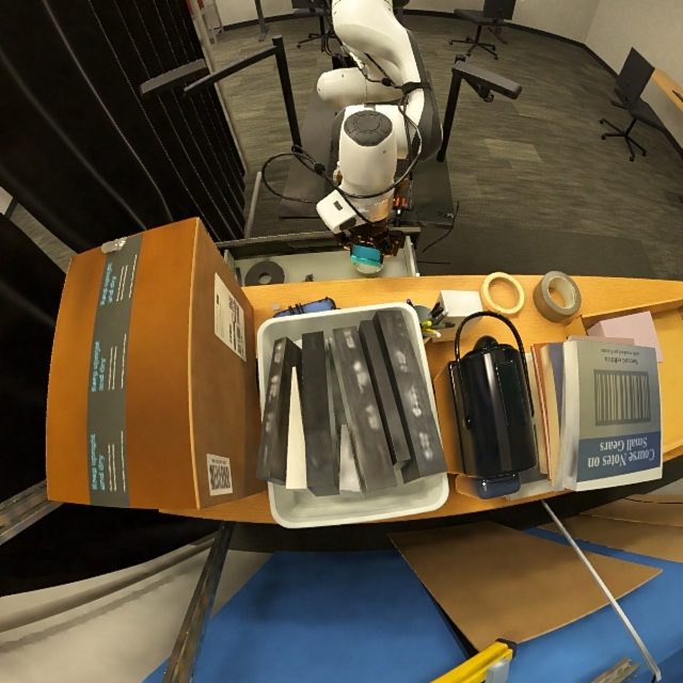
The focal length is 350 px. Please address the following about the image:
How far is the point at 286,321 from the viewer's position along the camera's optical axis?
56.8 centimetres

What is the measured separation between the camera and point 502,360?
17.52 inches

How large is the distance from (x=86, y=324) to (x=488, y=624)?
89.0cm

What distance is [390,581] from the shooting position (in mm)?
960

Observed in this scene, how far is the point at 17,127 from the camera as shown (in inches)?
14.72

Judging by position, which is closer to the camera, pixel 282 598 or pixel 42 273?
pixel 42 273

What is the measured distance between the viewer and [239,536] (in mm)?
1422

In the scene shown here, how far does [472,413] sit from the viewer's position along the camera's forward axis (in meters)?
0.46

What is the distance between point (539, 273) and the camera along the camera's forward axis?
1.81 m

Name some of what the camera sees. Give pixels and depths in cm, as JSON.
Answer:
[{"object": "book", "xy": [554, 390], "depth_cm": 47.9}, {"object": "black machine", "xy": [494, 425], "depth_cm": 42.4}, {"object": "cardboard shipping box", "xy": [179, 334], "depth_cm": 38.6}, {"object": "grey duct tape roll", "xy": [539, 295], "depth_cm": 68.2}, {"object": "dark grey block", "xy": [362, 438], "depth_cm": 45.1}, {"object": "cyan block", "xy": [370, 255], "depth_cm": 72.4}]

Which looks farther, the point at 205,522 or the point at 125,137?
the point at 205,522

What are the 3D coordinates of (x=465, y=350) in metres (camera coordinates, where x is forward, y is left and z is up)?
(0.685, -0.258, -0.019)

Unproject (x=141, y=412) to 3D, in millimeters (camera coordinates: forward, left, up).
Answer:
(355, 236, -84)

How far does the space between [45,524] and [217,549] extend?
478 mm

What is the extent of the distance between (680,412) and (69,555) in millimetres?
1472

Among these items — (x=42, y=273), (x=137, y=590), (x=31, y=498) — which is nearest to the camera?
(x=31, y=498)

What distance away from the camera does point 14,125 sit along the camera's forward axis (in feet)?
1.19

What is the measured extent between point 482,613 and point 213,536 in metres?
1.33
